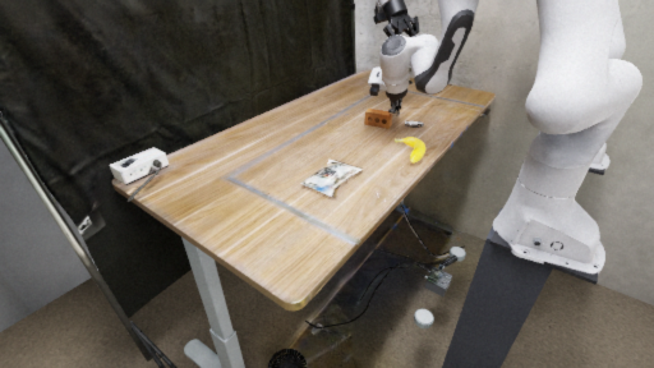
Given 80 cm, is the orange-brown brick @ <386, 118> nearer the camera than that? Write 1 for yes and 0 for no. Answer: 0
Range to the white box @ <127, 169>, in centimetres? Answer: 96.2 cm
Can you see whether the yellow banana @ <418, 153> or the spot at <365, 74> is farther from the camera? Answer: The spot at <365, 74>
